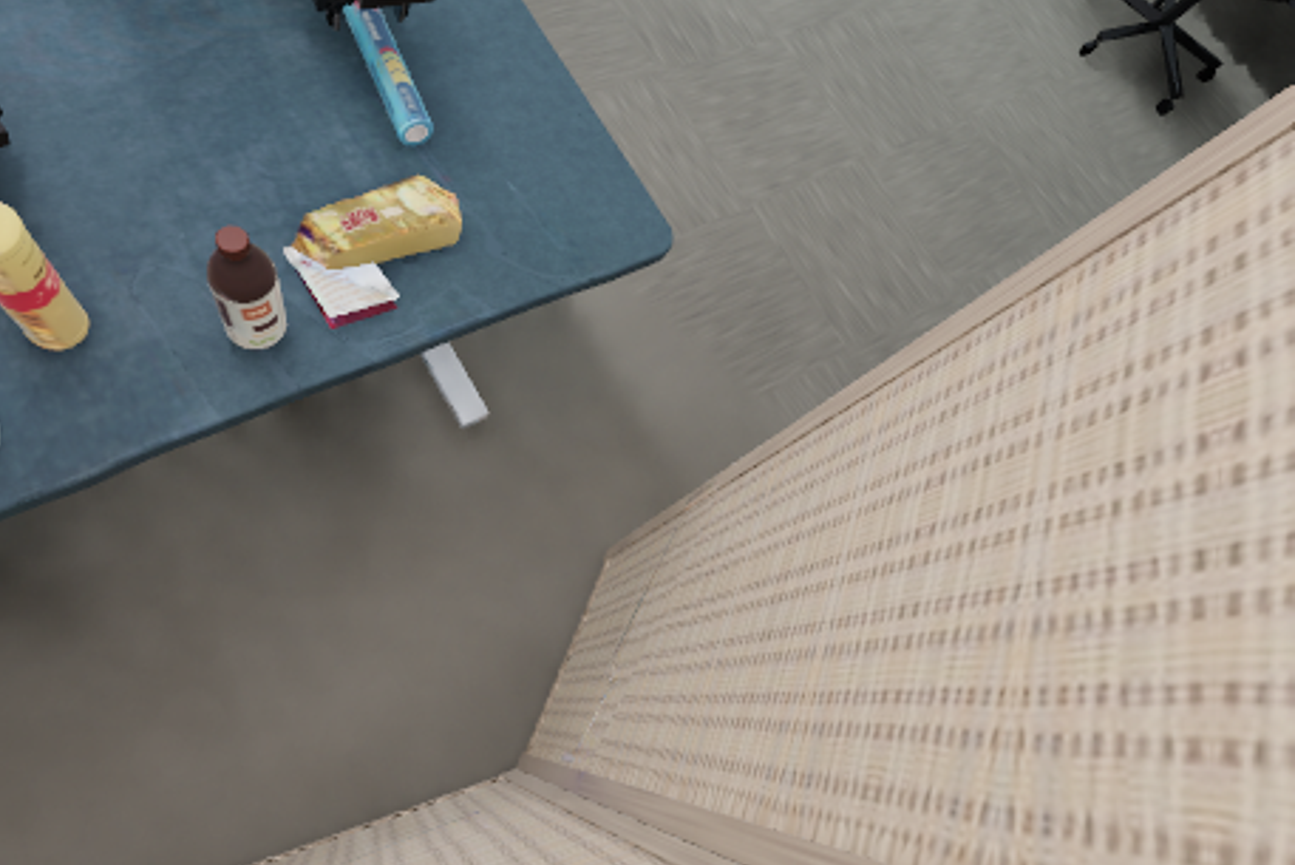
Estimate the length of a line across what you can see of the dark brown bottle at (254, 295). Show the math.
Physical size ≈ 6.6 cm
Edges: (216, 303), (279, 290)
Size in the image = √((279 - 216)² + (303 - 290)²) = 64 px
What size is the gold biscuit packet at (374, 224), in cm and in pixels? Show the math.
Physical size ≈ 22.1 cm
Edges: (292, 245), (459, 204)
Size in the image = √((459 - 292)² + (245 - 204)²) = 172 px
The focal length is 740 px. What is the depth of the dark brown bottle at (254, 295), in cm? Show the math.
Distance = focal length × physical size / size in the image = 740 × 6.6 / 64 = 76.3 cm
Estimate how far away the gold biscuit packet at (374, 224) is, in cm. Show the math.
Distance = focal length × physical size / size in the image = 740 × 22.1 / 172 = 95.1 cm
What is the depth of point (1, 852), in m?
1.270
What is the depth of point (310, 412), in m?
1.638
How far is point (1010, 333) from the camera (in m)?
0.578
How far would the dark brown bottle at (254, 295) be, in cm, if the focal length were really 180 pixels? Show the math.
Distance = focal length × physical size / size in the image = 180 × 6.6 / 64 = 18.6 cm
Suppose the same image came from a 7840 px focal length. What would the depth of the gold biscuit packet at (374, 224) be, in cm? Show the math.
Distance = focal length × physical size / size in the image = 7840 × 22.1 / 172 = 1007.3 cm
